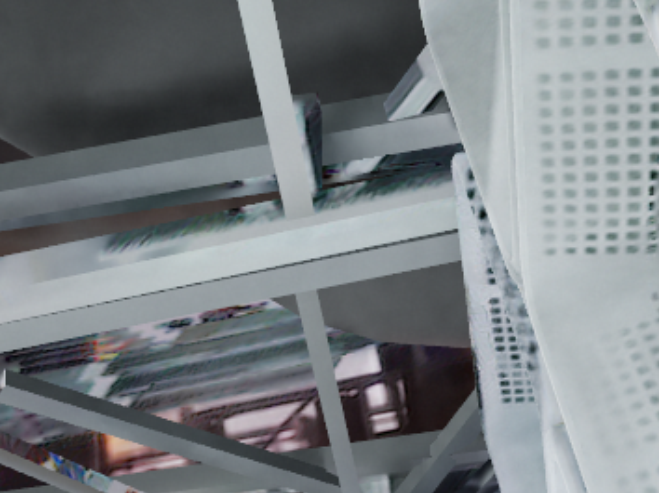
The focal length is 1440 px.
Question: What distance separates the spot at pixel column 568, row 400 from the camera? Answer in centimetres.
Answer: Around 83.1cm

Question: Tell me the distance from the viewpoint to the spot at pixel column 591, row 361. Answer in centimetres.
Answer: Around 84.0cm

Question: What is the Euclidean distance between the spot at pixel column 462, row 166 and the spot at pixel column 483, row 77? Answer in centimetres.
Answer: Around 7.1cm

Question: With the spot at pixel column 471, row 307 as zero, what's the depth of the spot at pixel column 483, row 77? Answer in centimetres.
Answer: Around -17.1cm

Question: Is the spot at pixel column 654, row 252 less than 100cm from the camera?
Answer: Yep

